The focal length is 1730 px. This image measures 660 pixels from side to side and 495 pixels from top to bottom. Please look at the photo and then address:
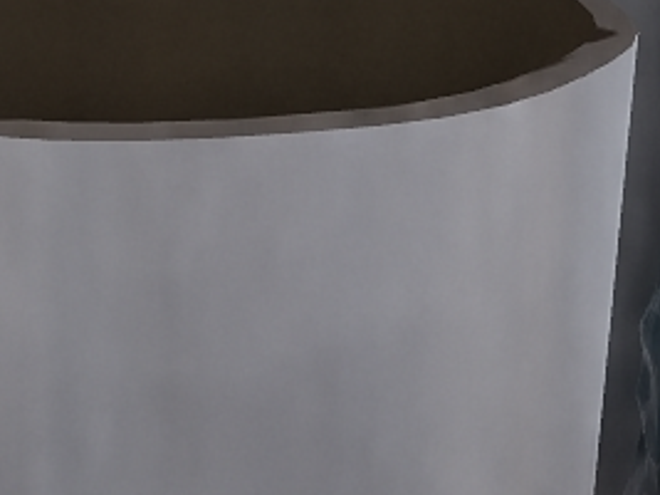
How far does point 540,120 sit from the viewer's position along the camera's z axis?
6.5cm

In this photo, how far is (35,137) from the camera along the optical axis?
0.190 ft

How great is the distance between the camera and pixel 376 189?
6.1cm

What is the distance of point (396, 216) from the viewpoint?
62mm

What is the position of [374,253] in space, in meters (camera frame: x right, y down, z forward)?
(0.002, 0.000, 0.062)

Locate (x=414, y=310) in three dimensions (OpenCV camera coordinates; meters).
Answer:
(0.003, 0.002, 0.063)

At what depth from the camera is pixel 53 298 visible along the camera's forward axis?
60 mm

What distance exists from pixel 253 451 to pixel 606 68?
0.02m

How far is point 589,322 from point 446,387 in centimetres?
1.1

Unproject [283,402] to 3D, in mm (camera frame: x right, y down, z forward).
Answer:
(-2, 6, 62)

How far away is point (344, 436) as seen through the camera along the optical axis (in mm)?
64

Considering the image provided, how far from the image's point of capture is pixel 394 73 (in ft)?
0.31

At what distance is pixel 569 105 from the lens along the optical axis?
0.218 ft

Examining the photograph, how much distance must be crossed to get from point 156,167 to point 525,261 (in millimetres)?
16

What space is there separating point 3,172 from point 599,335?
2.9 cm

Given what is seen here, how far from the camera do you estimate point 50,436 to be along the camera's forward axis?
0.06 meters
